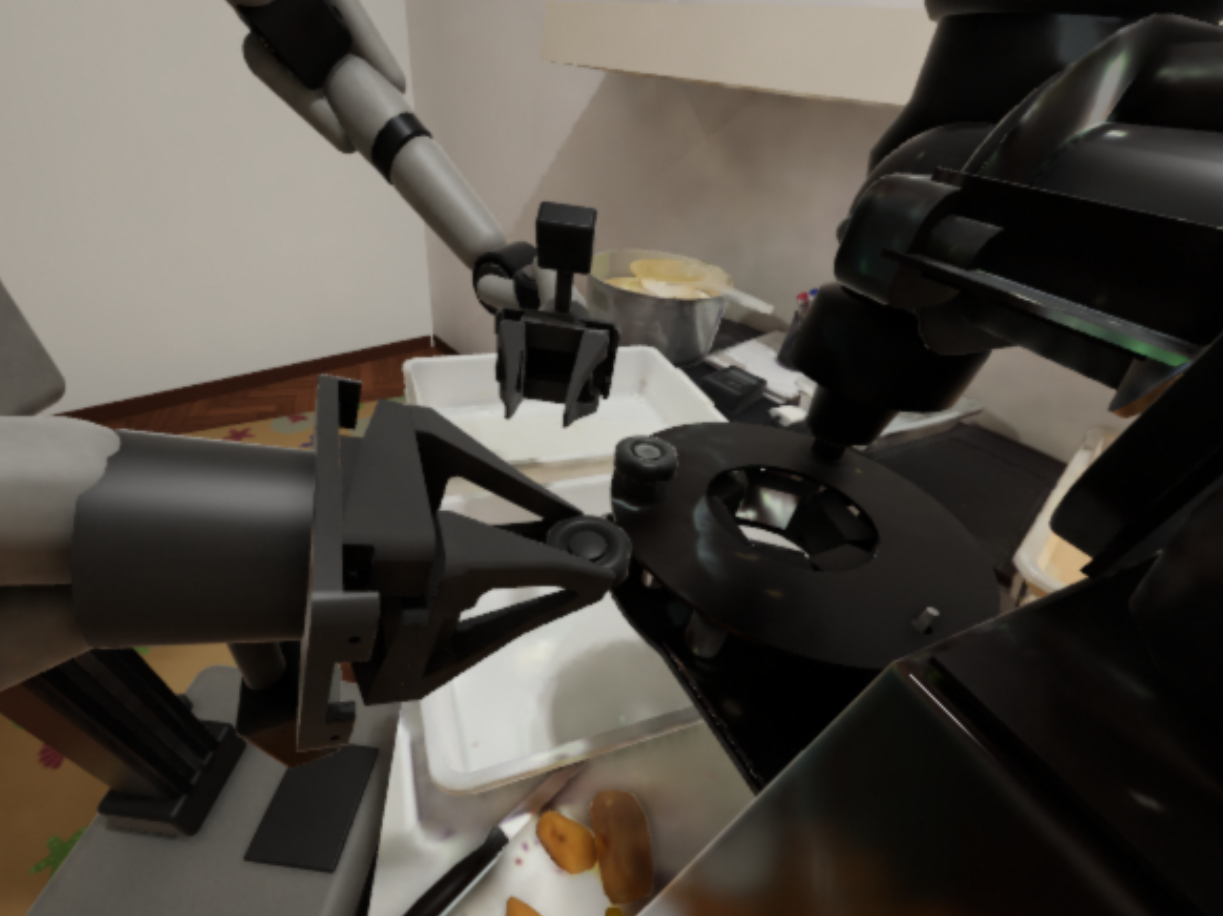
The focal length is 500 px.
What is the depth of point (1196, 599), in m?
0.074
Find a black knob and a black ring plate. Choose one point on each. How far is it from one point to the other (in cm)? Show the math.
Black knob: at (639, 450), depth ~ 26.6 cm
Black ring plate: at (887, 608), depth ~ 22.7 cm
Gap in the image plane ~ 13.3 cm
Depth gap = 26.6 - 22.7 = 3.9 cm
Distance = sqrt(gap in the image plane**2 + depth gap**2) = sqrt(13.3**2 + 3.9**2) = 13.9 cm
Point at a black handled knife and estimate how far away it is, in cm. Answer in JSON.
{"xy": [469, 866], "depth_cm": 36.8}
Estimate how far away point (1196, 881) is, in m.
0.066
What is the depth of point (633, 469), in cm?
25.8
